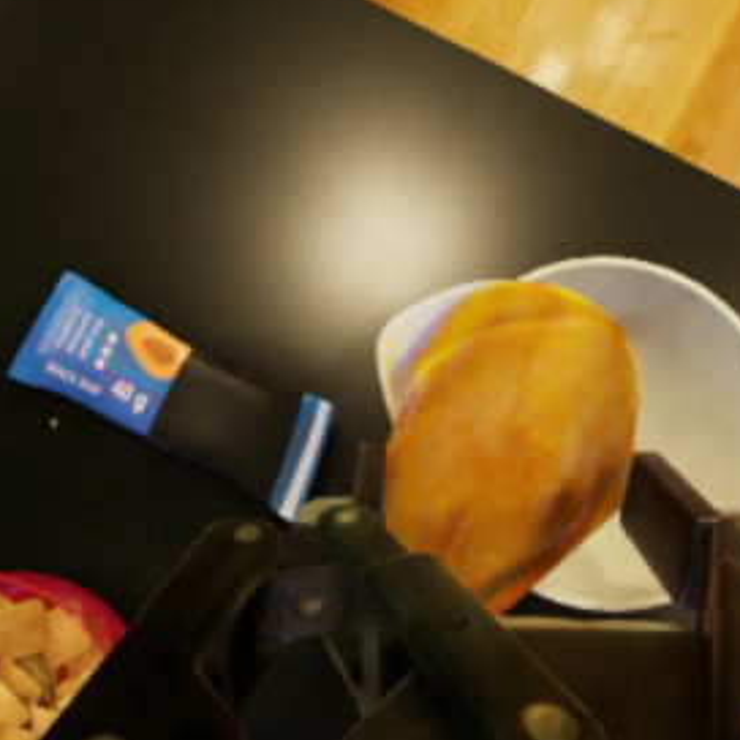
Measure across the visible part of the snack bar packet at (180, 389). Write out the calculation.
Physical span ≈ 4.2 cm
Endpoints: (153, 443), (200, 351)
Span in the image = sqrt((200 - 153)^2 + (443 - 351)^2) = 103 px
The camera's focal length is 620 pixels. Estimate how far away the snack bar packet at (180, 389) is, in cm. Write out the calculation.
Distance from the camera = focal length * physical span / span in the image = 620 * 4.2 / 103 = 25.3 cm
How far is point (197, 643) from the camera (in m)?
0.09
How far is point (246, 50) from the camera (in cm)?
28.3
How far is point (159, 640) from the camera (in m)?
0.09
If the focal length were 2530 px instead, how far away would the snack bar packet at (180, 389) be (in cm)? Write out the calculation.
Distance from the camera = focal length * physical span / span in the image = 2530 * 4.2 / 103 = 103.2 cm
